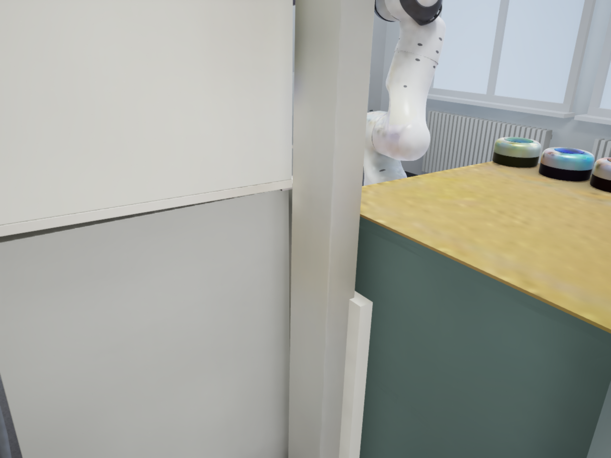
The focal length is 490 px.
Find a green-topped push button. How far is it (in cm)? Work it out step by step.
Pixel: (509, 153)
Opposite edges: (515, 167), (517, 142)
Size in pixels = √((517 − 515)² + (167 − 142)²) = 25 px
True size ≈ 3.9 cm
Depth = focal length × true size ÷ size in pixels = 490 × 3.9 ÷ 25 = 76.4 cm
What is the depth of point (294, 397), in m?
0.67
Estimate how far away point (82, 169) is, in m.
0.44
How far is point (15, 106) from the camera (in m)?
0.39
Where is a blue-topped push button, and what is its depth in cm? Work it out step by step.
Pixel: (579, 171)
Opposite edges: (565, 180), (567, 153)
Size in pixels = √((567 − 565)² + (180 − 153)²) = 27 px
True size ≈ 4.0 cm
Depth = focal length × true size ÷ size in pixels = 490 × 4.0 ÷ 27 = 72.6 cm
